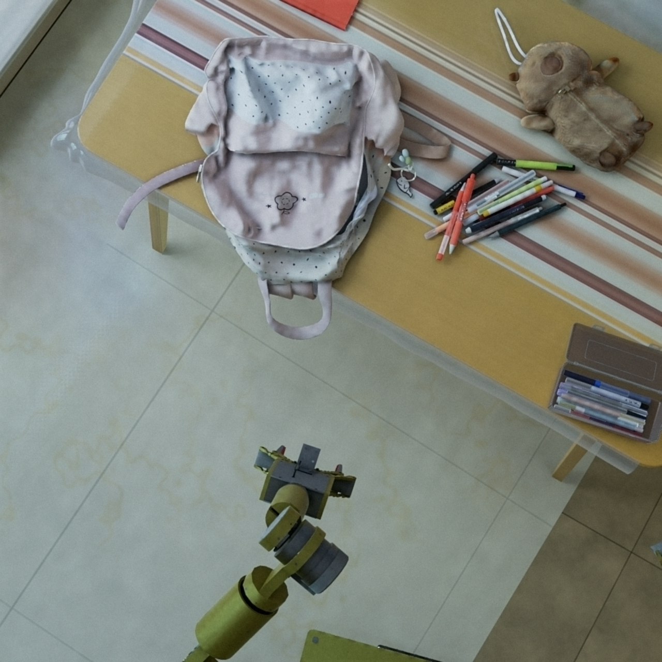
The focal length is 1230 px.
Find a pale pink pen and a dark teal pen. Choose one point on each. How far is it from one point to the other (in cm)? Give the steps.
Pale pink pen: pixel (529, 213), depth ≈ 213.3 cm
Dark teal pen: pixel (528, 221), depth ≈ 213.2 cm
Offset in the image plane ≈ 1.4 cm
Depth offset = 213.3 - 213.2 = 0.1 cm
Distance = sqrt(offset in the image plane^2 + depth offset^2) = sqrt(1.4^2 + 0.1^2) = 1.4 cm
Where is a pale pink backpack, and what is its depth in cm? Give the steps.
Pixel: (287, 151)
Edges: (234, 248), (366, 50)
Size in the image = sqrt((366 - 234)^2 + (248 - 50)^2) = 238 px
Actual size ≈ 40.7 cm
Depth = focal length * actual size / size in the image = 1230 * 40.7 / 238 = 210.3 cm
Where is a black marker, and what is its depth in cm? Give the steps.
Pixel: (460, 182)
Edges: (430, 207), (496, 153)
Size in the image = sqrt((496 - 430)^2 + (207 - 153)^2) = 85 px
Actual size ≈ 15.1 cm
Depth = focal length * actual size / size in the image = 1230 * 15.1 / 85 = 218.5 cm
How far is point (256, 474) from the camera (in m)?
2.800
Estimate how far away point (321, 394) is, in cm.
283.6
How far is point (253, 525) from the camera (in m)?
2.778
